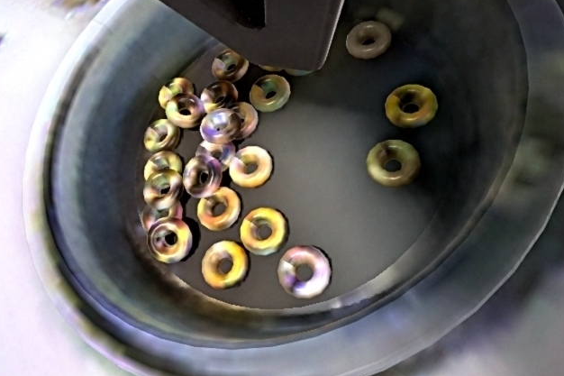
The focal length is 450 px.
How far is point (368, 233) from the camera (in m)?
0.097
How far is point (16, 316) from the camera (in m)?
0.096
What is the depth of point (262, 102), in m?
0.120
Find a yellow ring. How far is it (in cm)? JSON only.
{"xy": [405, 121], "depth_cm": 10.2}
